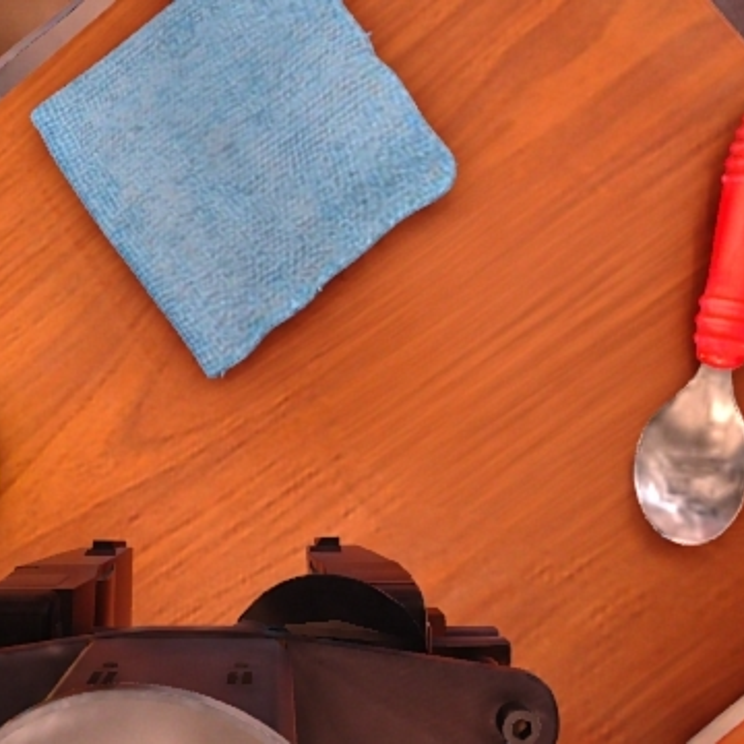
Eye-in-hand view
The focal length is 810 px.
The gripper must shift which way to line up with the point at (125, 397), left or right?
Horizontally, the point at (125, 397) is offset from the gripper to the left.
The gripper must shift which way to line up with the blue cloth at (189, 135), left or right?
Horizontally, the blue cloth at (189, 135) is offset from the gripper to the left.
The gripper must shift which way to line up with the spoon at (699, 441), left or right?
Horizontally, the spoon at (699, 441) is offset from the gripper to the right.
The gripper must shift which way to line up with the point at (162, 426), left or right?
Horizontally, the point at (162, 426) is offset from the gripper to the left.
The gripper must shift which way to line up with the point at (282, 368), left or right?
Horizontally, the point at (282, 368) is offset from the gripper to the right.
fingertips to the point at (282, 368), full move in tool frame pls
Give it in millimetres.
The hand-frame displacement from the fingertips to the point at (282, 368) is 14 mm to the right, 53 mm up and 80 mm forward.
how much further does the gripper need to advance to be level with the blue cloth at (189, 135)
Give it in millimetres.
In the gripper's forward direction, the gap from the tips to the blue cloth at (189, 135) measures 73 mm.
